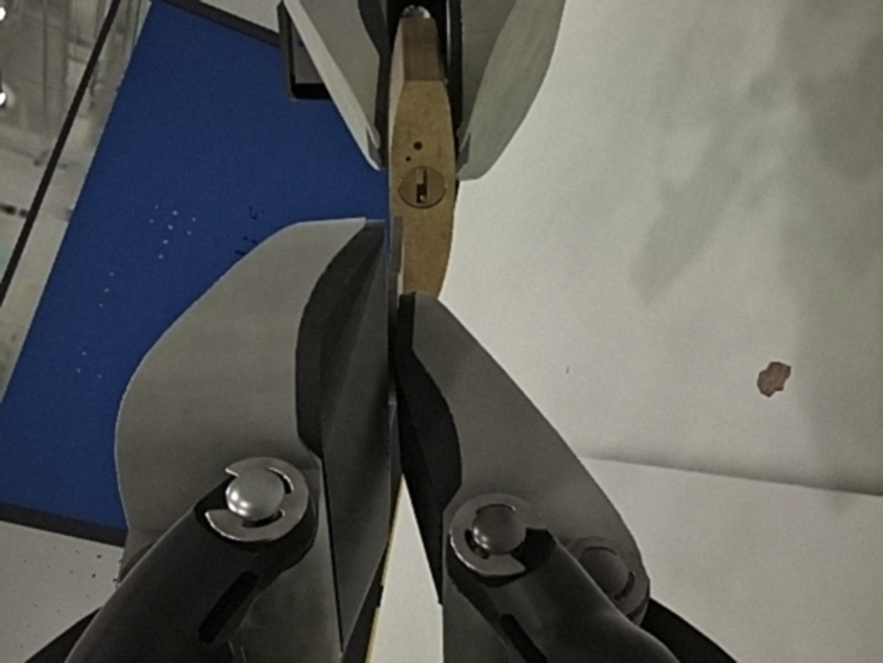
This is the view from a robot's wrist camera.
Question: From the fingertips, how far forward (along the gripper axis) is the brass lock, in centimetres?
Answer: 3.9 cm

